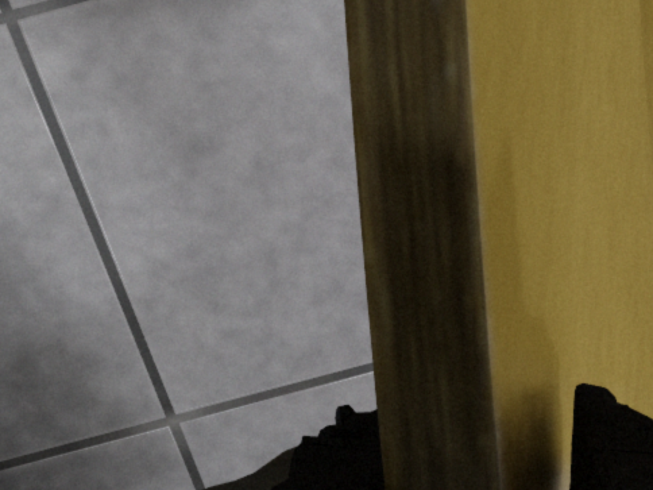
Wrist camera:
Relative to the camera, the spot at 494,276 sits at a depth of 127 mm.
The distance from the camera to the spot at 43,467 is 1123 mm.
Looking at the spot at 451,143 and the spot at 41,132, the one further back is the spot at 41,132.
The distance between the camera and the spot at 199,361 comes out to 1086 mm.
